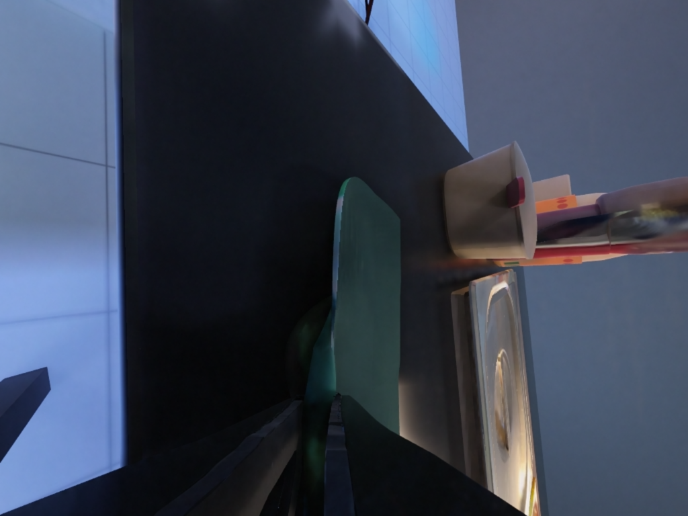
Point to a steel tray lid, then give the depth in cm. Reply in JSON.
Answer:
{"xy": [500, 480], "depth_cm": 23.3}

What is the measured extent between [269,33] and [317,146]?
0.047 metres

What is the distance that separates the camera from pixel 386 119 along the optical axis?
15.6cm

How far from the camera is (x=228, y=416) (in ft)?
0.231

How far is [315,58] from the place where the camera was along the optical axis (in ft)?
0.363

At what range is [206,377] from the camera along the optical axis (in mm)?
67

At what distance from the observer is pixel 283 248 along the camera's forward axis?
0.089 m

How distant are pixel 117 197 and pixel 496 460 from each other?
35.9 cm

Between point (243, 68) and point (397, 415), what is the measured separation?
0.588 ft

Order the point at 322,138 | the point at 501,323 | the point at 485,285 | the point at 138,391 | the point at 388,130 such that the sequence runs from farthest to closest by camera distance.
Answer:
1. the point at 501,323
2. the point at 485,285
3. the point at 388,130
4. the point at 322,138
5. the point at 138,391

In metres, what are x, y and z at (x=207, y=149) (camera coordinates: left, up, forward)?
(0.045, 0.036, 0.072)

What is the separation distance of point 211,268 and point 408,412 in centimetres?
15.3

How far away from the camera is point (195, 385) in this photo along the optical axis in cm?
6.5

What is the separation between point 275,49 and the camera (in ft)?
0.308

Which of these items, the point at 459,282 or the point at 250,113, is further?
the point at 459,282

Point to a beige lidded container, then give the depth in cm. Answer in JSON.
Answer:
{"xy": [482, 211], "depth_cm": 19.1}

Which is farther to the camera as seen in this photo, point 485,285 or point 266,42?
point 485,285

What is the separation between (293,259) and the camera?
9.2 cm

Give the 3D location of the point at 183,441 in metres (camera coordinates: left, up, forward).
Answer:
(0.046, -0.052, 0.062)
